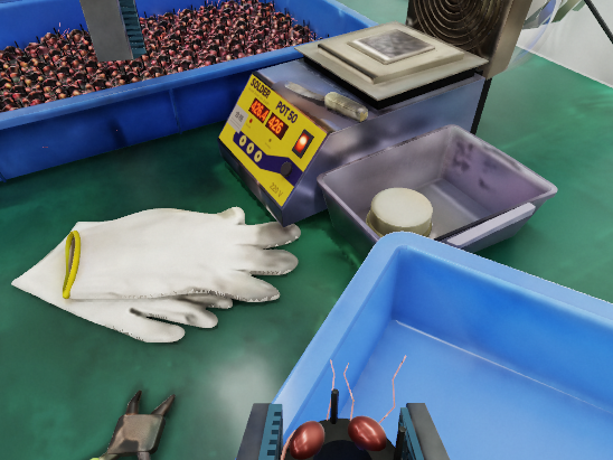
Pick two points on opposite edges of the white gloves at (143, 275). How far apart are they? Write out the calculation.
Physical size ≈ 22.0 cm
Opposite edges: (19, 277), (285, 273)
Size in pixels = √((285 - 19)² + (277 - 273)²) = 266 px
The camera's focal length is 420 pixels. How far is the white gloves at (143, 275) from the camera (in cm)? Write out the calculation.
Depth = focal length × physical size / size in pixels = 420 × 22.0 / 266 = 34.7 cm
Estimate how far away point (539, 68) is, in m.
0.628
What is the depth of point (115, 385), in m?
0.288
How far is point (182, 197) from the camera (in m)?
0.425
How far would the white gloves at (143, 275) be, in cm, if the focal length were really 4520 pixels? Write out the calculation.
Depth = focal length × physical size / size in pixels = 4520 × 22.0 / 266 = 373.8 cm
